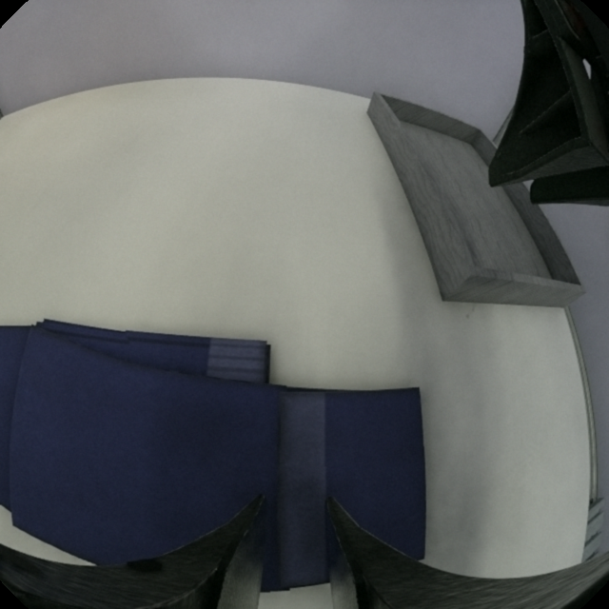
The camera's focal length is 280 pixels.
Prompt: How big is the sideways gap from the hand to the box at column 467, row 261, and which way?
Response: To be in line with the box, the fingertips should slide 119 mm to the right.

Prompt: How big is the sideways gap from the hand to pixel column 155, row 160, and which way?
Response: To be in line with pixel column 155, row 160, the fingertips should slide 147 mm to the left.

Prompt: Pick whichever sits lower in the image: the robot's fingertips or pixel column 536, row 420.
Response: The robot's fingertips are lower in the image.

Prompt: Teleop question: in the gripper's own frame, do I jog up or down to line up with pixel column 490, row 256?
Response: To aim directly at pixel column 490, row 256, the end effector must shift, in its own frame, up.

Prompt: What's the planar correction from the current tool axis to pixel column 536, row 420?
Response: Aligning the claw with pixel column 536, row 420 in the tool frame takes 199 mm to the right and 46 mm down.

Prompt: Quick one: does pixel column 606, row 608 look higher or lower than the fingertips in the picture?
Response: Pixel column 606, row 608 is lower in the picture.

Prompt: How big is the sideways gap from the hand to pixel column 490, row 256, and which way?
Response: To be in line with pixel column 490, row 256, the fingertips should slide 189 mm to the right.

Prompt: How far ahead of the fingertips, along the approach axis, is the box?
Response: Measured along the approach axis, the fingertips are short of the box by 112 mm.

